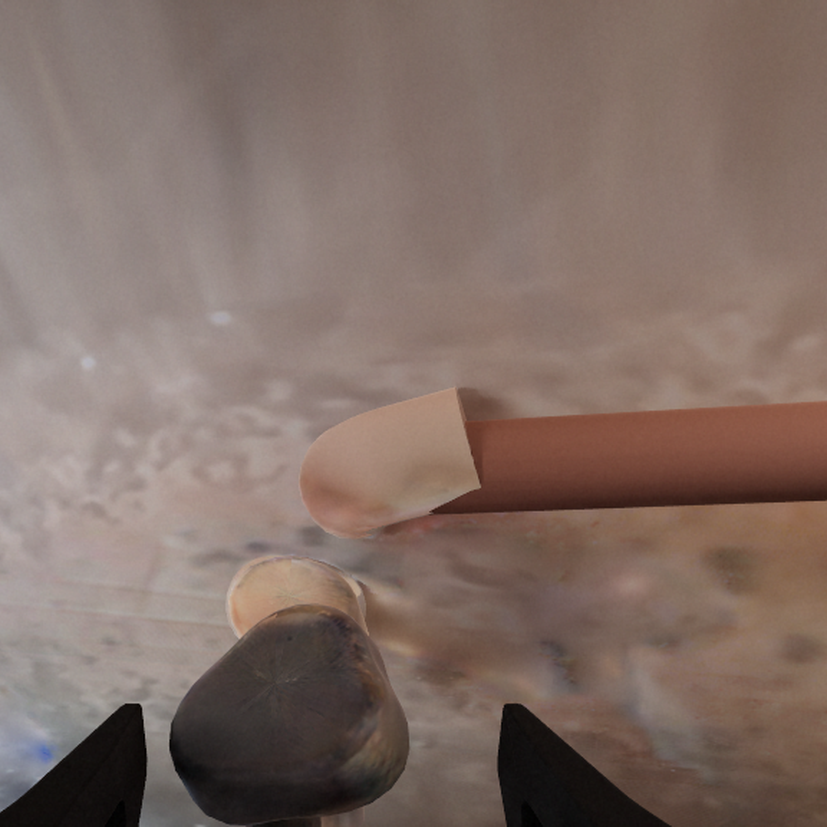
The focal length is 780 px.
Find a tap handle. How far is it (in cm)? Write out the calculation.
Location: (231, 737)
Opposite edges: (175, 768), (388, 680)
Span in the image = sqrt((388 - 175)^2 + (768 - 680)^2) = 230 px
True span ≈ 3.5 cm
Distance from the camera = focal length * true span / span in the image = 780 * 3.5 / 230 = 11.9 cm
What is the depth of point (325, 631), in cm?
12.4
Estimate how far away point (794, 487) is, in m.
0.19
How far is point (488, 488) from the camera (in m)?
0.20
